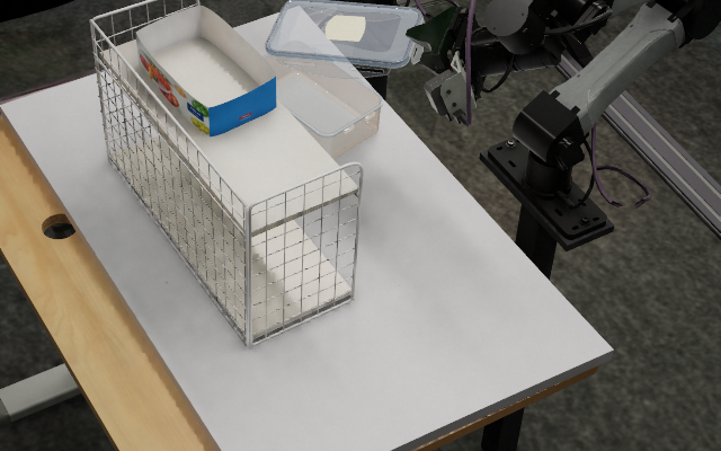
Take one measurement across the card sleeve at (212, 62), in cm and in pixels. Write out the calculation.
Physical size ≈ 12.8 cm
Opposite edges: (171, 104), (240, 35)
Size in pixels = √((240 − 171)² + (104 − 35)²) = 98 px
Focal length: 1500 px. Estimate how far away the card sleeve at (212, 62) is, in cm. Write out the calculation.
Distance from the camera = focal length × physical size ÷ size in pixels = 1500 × 12.8 ÷ 98 = 195.9 cm
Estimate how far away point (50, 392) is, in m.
2.534
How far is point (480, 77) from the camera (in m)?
1.868
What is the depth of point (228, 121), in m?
1.840
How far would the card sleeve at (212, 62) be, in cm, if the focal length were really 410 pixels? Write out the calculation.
Distance from the camera = focal length × physical size ÷ size in pixels = 410 × 12.8 ÷ 98 = 53.6 cm
